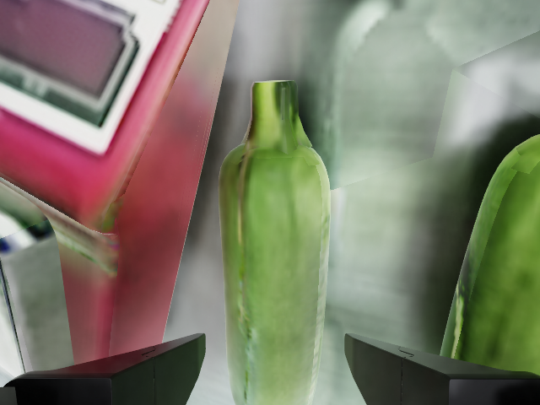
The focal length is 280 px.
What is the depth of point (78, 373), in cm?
7.2
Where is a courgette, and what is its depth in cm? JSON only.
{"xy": [294, 251], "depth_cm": 12.2}
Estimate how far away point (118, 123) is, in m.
0.091
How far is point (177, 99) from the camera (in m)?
0.097
